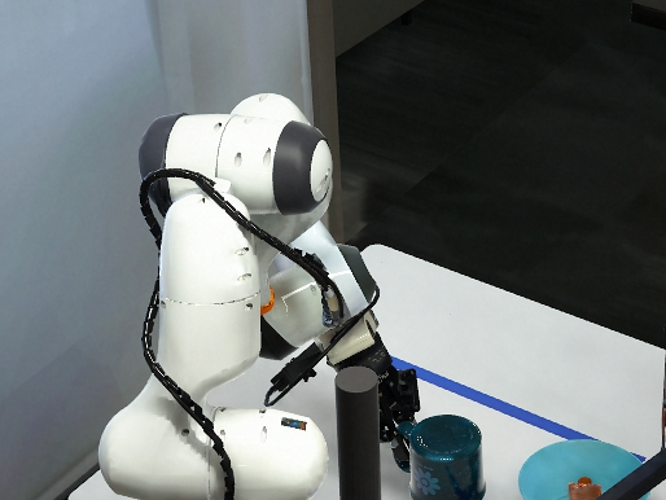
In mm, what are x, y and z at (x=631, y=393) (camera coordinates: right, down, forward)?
(437, 210, 3016)

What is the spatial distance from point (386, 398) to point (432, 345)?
15.16 inches

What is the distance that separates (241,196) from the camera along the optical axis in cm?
224.0

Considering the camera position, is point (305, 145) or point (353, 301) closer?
point (305, 145)

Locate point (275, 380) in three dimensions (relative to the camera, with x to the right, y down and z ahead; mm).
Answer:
(-77, 175, 2762)

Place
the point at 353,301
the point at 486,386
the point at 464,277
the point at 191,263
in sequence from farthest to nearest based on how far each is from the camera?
1. the point at 464,277
2. the point at 486,386
3. the point at 353,301
4. the point at 191,263

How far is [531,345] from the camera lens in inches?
122.83

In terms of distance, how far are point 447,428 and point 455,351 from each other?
38.1 cm

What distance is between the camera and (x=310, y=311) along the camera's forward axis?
2588 mm

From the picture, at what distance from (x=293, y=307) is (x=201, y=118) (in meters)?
0.393

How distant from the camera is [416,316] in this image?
3191 millimetres

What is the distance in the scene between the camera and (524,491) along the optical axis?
276.2 cm

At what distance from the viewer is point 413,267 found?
3300 mm

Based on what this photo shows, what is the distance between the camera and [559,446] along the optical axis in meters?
2.825

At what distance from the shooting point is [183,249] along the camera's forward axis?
2185mm

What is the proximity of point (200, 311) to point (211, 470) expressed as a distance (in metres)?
0.182

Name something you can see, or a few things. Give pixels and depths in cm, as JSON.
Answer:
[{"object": "dark teal cup", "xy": [450, 470], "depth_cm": 269.8}]

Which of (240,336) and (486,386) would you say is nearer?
(240,336)
